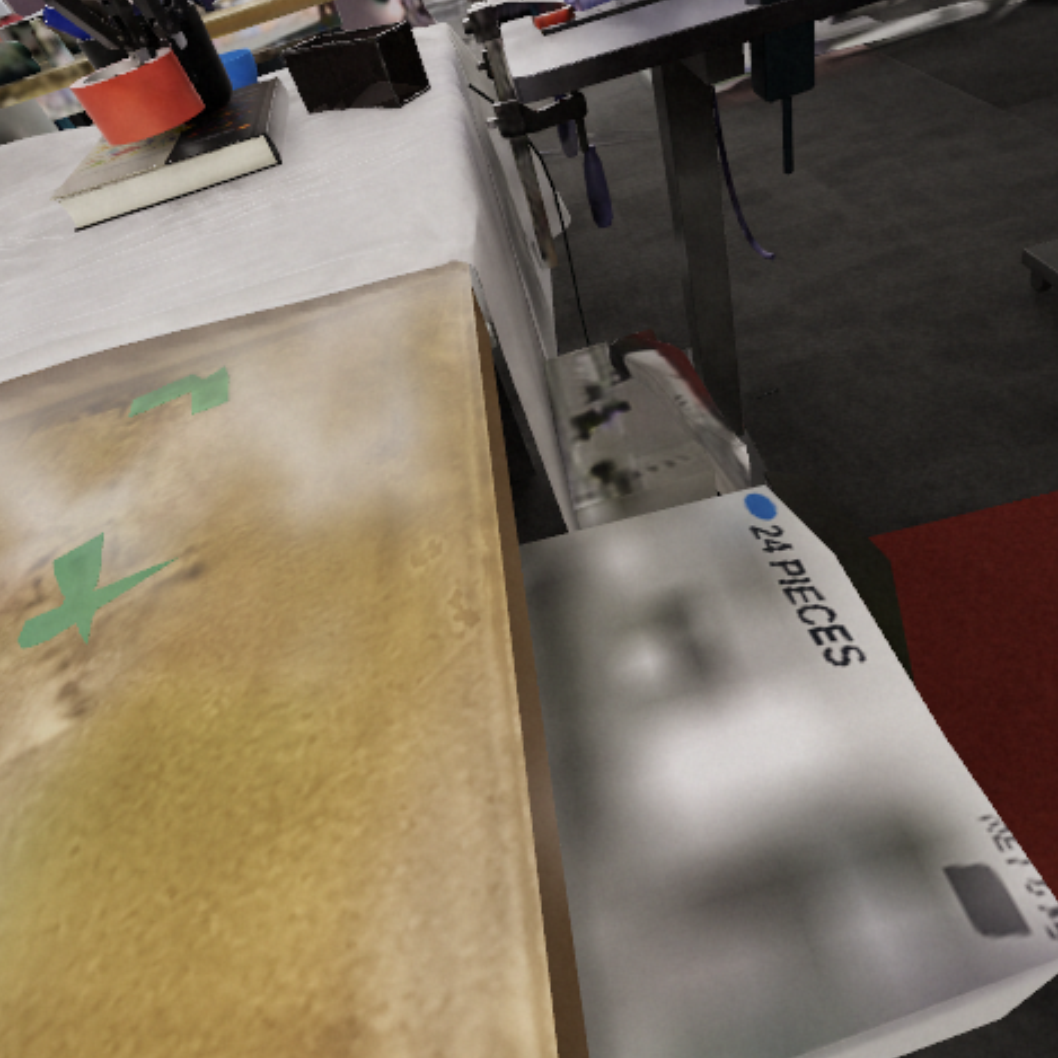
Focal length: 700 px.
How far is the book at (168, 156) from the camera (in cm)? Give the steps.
Physical size ≈ 24.6 cm
Edges: (54, 194), (288, 117)
Size in the image = √((288 - 54)² + (194 - 117)²) = 246 px
Depth = focal length × physical size / size in the image = 700 × 24.6 / 246 = 70.0 cm
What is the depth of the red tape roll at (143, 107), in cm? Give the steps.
Physical size ≈ 9.5 cm
Edges: (92, 119), (184, 74)
Size in the image = √((184 - 92)² + (119 - 74)²) = 102 px
Depth = focal length × physical size / size in the image = 700 × 9.5 / 102 = 65.2 cm
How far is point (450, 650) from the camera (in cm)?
23.9
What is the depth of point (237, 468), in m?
0.344
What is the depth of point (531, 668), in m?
0.265
